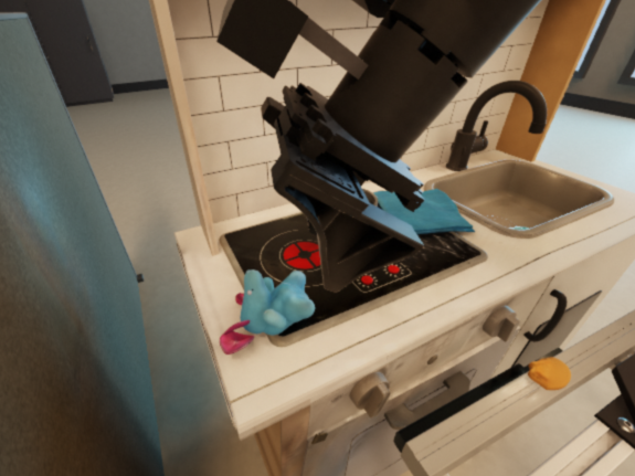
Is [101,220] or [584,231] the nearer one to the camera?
[584,231]

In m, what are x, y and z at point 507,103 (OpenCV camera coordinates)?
(0.349, -0.251, 0.633)

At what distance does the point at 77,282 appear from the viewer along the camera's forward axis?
1.500ft

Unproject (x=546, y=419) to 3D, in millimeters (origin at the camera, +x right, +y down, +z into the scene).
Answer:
(517, 416, 777)

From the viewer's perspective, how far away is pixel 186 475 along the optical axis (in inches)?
24.98

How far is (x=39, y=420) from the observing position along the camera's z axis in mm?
255

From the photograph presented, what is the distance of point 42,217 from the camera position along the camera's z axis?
0.396 m

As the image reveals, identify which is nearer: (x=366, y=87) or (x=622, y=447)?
(x=366, y=87)

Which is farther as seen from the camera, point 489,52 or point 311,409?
point 311,409

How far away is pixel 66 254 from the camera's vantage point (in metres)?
0.445

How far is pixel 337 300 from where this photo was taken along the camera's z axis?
327 millimetres

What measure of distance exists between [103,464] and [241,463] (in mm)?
380

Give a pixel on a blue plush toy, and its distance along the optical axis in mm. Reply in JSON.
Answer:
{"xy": [260, 307], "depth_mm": 277}

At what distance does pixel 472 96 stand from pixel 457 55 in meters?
0.488

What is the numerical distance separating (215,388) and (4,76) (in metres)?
0.736

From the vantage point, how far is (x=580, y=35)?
528mm

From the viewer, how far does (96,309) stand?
0.509 meters
